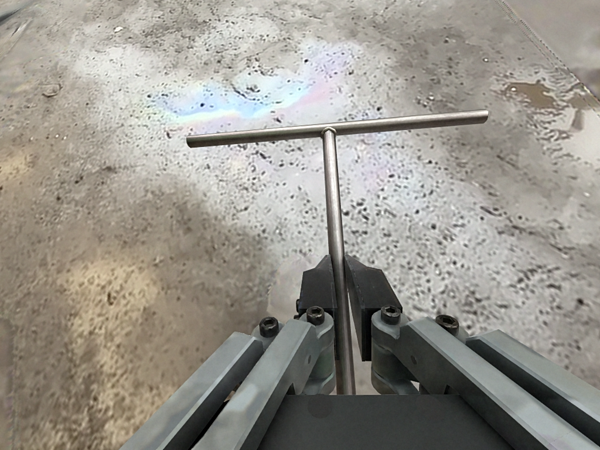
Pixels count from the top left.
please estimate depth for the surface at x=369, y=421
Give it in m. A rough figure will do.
It's 0.04 meters away.

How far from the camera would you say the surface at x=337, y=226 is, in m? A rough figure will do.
0.13 meters or so.

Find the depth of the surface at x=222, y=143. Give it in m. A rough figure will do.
0.17 meters.

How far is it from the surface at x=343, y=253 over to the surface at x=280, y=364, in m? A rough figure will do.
It's about 0.09 meters.

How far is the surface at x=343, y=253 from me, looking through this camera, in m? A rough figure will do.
It's 0.13 meters away.

